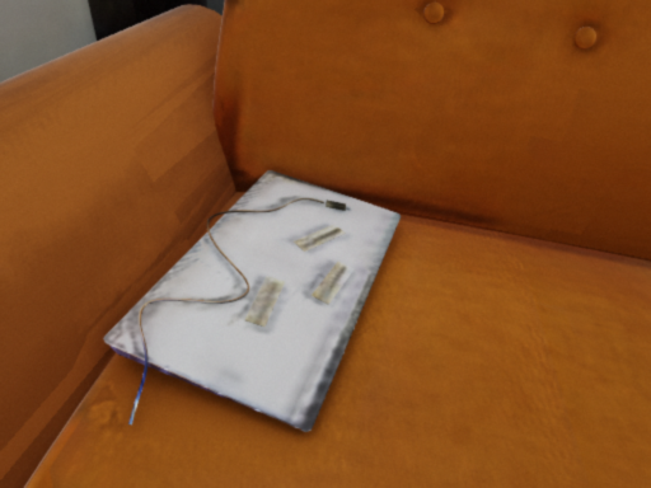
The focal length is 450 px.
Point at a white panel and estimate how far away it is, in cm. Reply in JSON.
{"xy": [210, 317], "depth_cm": 39.0}
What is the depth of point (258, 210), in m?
0.515
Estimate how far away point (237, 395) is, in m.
0.338
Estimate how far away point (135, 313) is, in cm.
38.1
